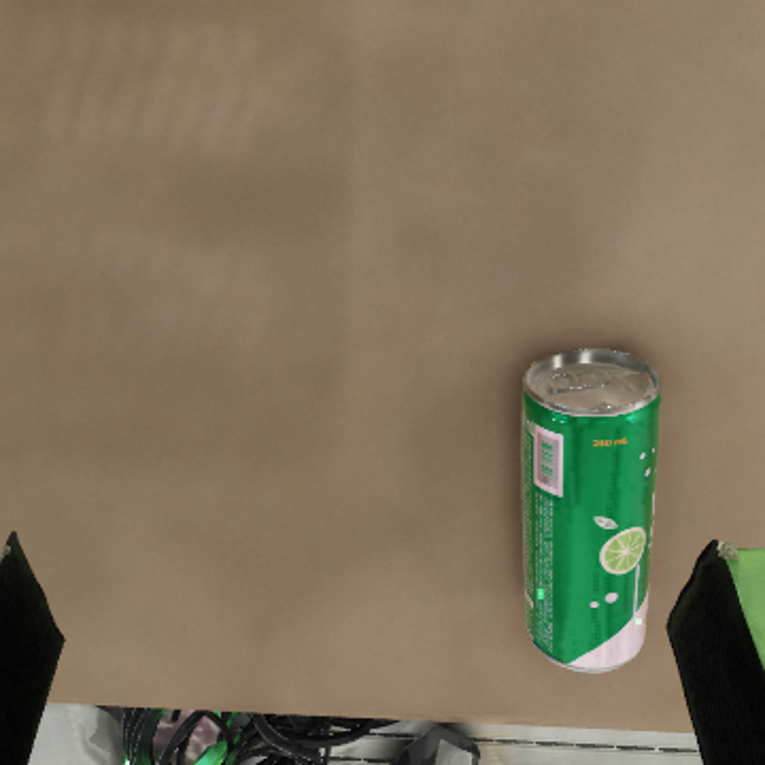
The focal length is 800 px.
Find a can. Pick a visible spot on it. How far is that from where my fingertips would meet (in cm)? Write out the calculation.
Where the fingertips would meet: at (366, 507), depth ≈ 11.5 cm
Can: at (591, 436), depth ≈ 28.7 cm
Ahead = object depth − fingertip depth = 28.7 − 11.5 = 17.2 cm
Right of the fingertips ≈ 8.0 cm
Down from the fingertips ≈ 0.2 cm
Straight-line distance = √(ahead² + right² + down²) = √(17.2² + 8.0² + 0.2²) = 19.0 cm
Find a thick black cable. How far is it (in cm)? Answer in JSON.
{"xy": [317, 742], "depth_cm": 56.1}
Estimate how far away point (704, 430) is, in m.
0.346
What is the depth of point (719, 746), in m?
0.095
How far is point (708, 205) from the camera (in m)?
0.301
